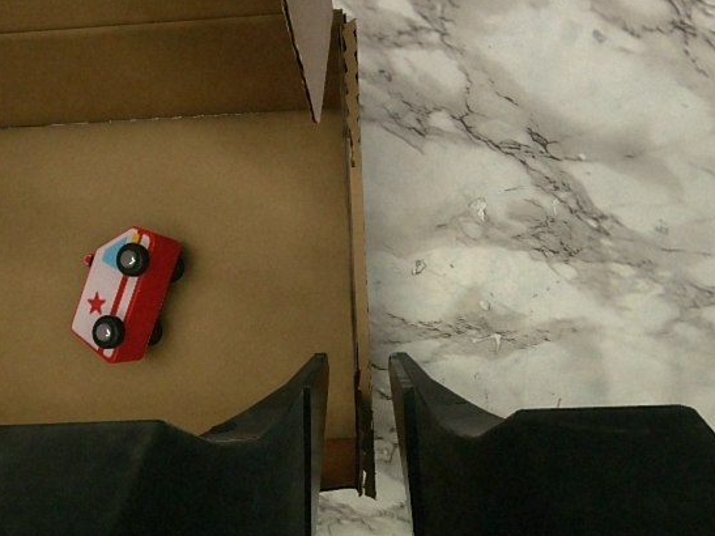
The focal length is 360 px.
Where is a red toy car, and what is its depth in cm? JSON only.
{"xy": [140, 269], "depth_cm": 16.7}
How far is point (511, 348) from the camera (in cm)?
19.6
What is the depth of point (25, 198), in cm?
19.9
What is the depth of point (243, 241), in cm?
19.6
